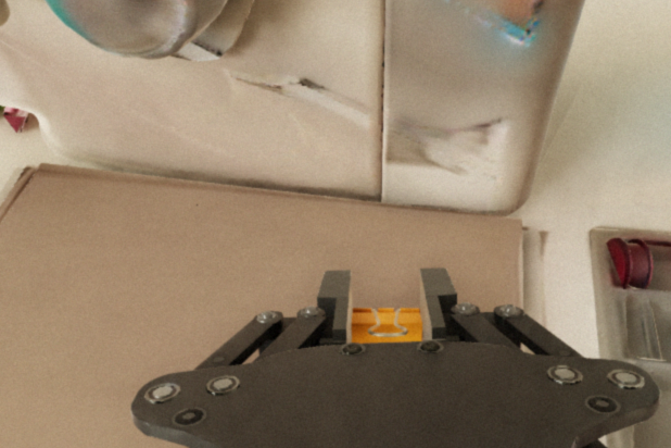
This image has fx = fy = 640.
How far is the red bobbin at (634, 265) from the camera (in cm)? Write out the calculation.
Physical size ≈ 1.8 cm
Edge pixels: (626, 242), (644, 289)
Apparent size = √((644 - 626)² + (289 - 242)²) = 50 px
Distance from the camera = focal length × physical size / apparent size = 640 × 1.8 / 50 = 23.0 cm
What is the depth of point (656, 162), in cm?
26.4
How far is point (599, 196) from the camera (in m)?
0.25
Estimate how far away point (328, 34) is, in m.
0.18
